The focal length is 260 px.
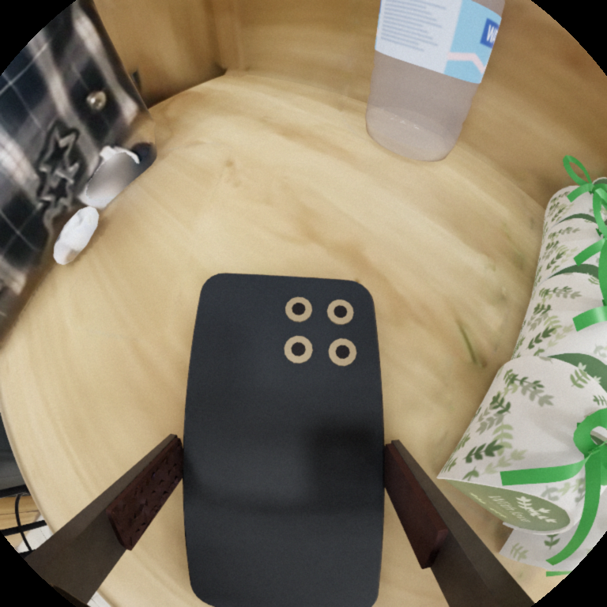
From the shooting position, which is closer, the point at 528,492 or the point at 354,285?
the point at 528,492

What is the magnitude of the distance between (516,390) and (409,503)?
6.9 centimetres

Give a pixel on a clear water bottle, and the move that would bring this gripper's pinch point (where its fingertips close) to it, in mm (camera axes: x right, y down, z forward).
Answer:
[416, 60], offset (84, -229, 12)

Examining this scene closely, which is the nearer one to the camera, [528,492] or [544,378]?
[528,492]

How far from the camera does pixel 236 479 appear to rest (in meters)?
0.088

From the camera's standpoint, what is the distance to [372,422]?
99 millimetres

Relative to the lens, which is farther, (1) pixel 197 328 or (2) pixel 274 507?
(1) pixel 197 328

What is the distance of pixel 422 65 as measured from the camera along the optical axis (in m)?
0.108

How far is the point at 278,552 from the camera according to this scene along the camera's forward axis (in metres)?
0.074

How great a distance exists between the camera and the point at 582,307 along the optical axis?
0.252 ft

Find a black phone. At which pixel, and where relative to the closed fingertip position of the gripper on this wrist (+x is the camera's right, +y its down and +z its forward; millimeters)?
[270, 525], offset (-4, 23, -16)

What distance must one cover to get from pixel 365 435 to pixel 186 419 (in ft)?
0.253

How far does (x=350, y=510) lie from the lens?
0.083 m

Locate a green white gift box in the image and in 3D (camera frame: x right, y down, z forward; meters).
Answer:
[535, 488], at (0.078, 0.062, 0.046)

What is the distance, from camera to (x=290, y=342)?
11.3 cm

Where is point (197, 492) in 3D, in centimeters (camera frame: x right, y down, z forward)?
(-4.5, 8.0, 8.5)

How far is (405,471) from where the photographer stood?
0.073m

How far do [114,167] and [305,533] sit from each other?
0.275m

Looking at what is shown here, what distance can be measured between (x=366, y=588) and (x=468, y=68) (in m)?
0.298

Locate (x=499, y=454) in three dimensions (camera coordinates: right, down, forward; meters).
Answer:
(0.074, 0.057, 0.068)
